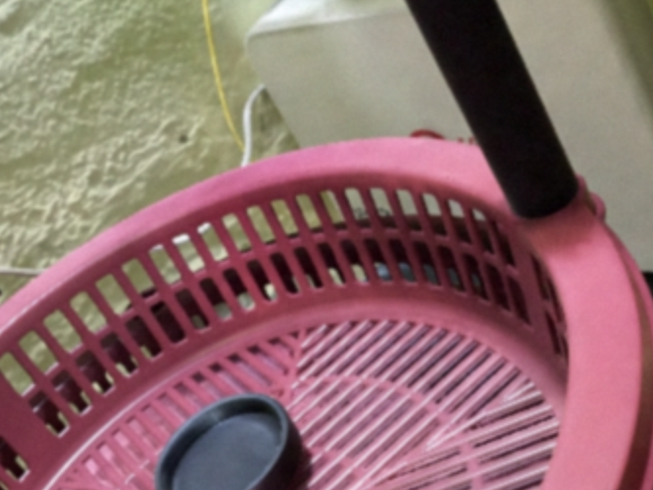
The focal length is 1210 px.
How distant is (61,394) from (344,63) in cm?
22.2

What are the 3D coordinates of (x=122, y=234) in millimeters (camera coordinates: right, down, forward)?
(-86, -4, 509)

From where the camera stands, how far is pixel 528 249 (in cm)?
39.3

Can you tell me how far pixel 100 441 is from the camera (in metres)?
0.51

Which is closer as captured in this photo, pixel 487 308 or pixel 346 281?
pixel 487 308

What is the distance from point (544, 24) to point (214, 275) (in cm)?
17.9

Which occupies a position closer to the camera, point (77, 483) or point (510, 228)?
point (510, 228)

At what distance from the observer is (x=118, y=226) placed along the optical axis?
516mm

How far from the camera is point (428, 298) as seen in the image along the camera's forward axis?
479mm

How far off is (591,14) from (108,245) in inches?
8.82

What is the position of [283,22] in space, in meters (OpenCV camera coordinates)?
(-0.022, -0.114, 0.621)

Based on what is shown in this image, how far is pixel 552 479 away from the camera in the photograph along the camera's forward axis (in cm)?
30.7

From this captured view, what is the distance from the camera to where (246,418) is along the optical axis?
460 mm

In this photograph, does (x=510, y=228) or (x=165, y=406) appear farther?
(x=165, y=406)

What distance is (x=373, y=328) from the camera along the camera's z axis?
0.49 metres

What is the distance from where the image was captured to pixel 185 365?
525mm

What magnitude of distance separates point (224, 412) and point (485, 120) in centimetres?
16.3

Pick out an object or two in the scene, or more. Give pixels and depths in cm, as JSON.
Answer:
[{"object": "black round cap", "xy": [238, 473], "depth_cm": 43.8}, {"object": "pink plastic basket", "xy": [626, 394], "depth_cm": 31.7}]
